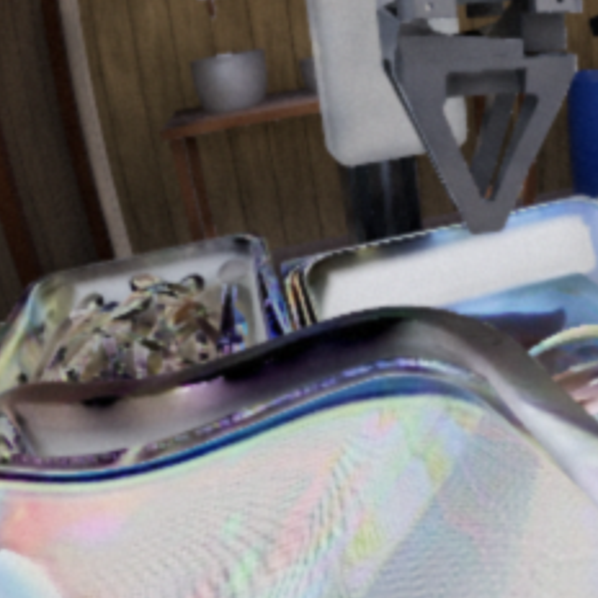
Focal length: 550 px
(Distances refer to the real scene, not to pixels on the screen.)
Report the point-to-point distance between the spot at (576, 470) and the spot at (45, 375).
roughly 418 millimetres
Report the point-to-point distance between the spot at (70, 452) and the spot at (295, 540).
roughly 169 millimetres
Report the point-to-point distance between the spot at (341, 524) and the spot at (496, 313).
roughly 341 millimetres
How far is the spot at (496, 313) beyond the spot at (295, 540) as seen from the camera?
roughly 296 millimetres
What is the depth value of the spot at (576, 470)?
roughly 170 millimetres
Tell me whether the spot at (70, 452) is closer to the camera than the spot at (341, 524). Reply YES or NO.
NO
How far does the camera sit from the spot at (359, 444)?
roughly 209 millimetres
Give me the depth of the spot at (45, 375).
roughly 445 millimetres
